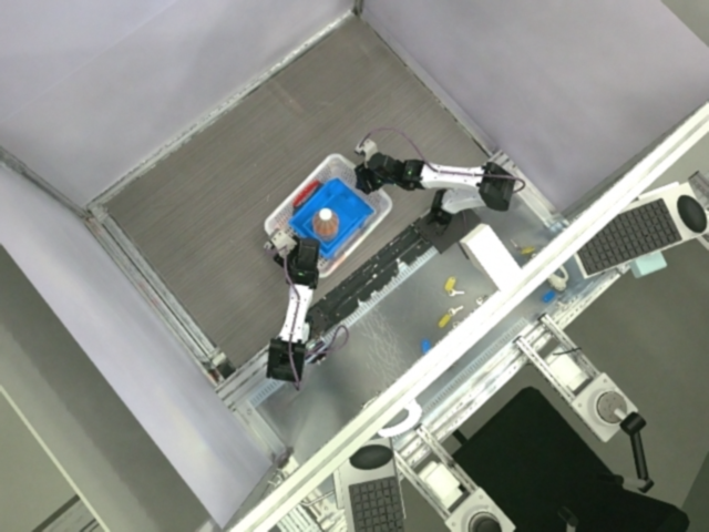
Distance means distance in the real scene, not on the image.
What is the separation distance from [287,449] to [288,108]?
1127 millimetres

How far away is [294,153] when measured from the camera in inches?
82.72

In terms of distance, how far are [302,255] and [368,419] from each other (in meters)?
0.813

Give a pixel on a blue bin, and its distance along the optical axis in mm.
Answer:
[297,218], 1976 mm

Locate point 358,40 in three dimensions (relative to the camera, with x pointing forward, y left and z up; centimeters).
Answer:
(219.5, -1.4, 79.6)

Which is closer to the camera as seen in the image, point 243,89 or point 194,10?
point 194,10

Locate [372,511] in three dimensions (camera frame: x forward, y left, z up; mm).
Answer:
(1529, -45, -603)

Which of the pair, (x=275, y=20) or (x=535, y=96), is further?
(x=275, y=20)

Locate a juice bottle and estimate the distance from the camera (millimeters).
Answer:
[322, 226], 1895 millimeters

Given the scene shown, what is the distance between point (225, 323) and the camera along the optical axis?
1.978 meters

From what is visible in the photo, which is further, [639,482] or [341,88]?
[341,88]

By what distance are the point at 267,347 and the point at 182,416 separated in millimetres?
661

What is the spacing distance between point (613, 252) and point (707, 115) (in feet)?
1.853

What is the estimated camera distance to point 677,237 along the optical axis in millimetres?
1646

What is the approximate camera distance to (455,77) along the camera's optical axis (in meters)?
2.050

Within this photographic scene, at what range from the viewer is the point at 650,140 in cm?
151.1

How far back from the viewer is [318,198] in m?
2.008

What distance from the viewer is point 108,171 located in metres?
1.987

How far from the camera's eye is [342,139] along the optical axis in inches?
83.42
